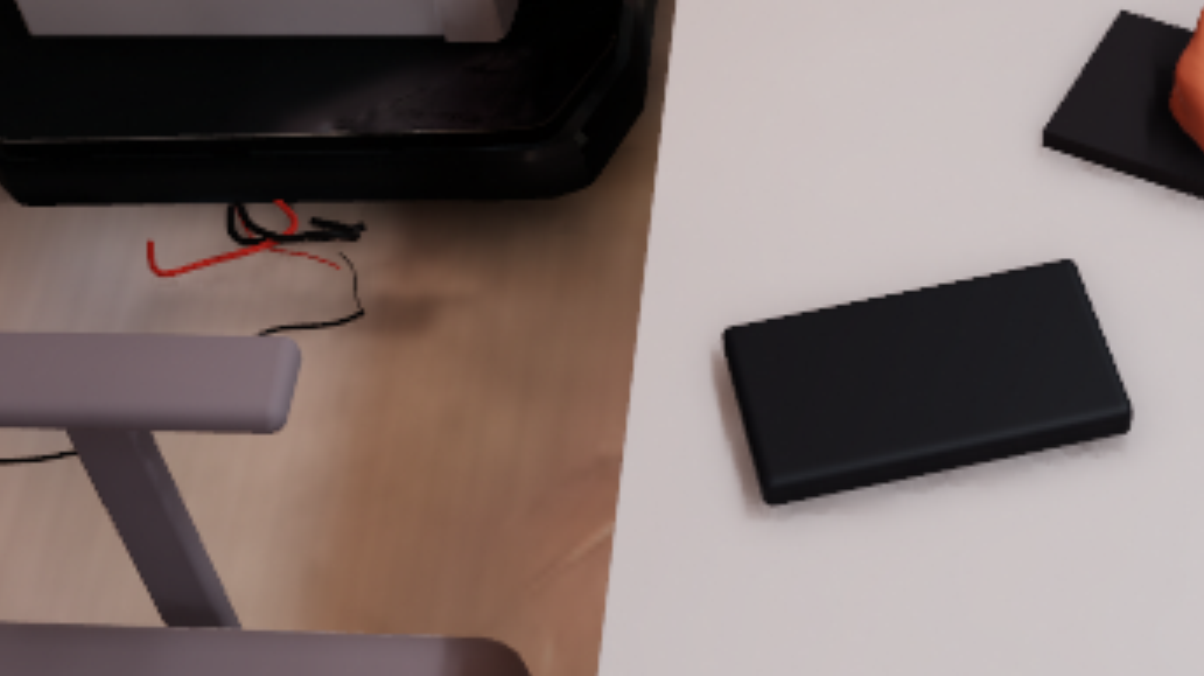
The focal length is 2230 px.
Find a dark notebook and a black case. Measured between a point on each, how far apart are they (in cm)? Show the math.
Dark notebook: at (1135, 85), depth ≈ 138.2 cm
Black case: at (967, 359), depth ≈ 125.4 cm
Gap across the image ≈ 21.4 cm
Depth gap = 138.2 - 125.4 = 12.8 cm
Total distance = √(gap across the image² + depth gap²) = √(21.4² + 12.8²) = 24.9 cm
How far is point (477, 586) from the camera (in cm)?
212.9
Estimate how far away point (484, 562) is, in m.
2.145
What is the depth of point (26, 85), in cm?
243.3
